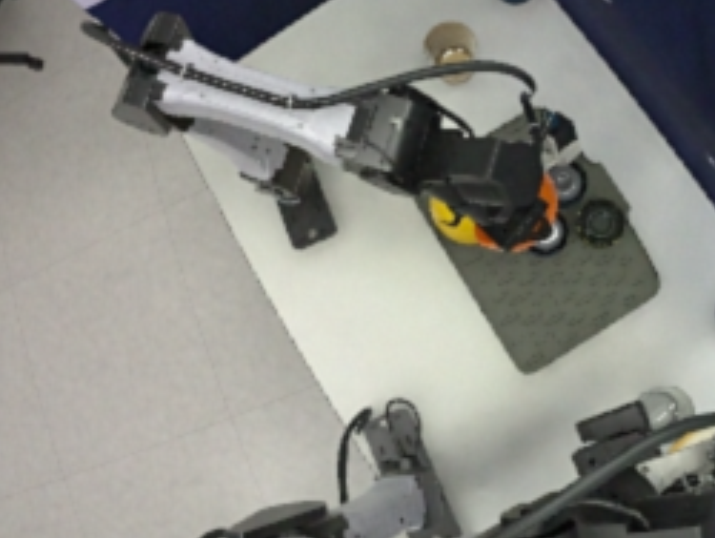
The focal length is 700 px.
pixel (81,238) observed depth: 1.98 m
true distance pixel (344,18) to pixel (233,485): 1.24 m
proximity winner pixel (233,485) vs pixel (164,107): pixel (164,107)
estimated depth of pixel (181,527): 1.79 m
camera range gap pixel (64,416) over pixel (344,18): 0.88 m
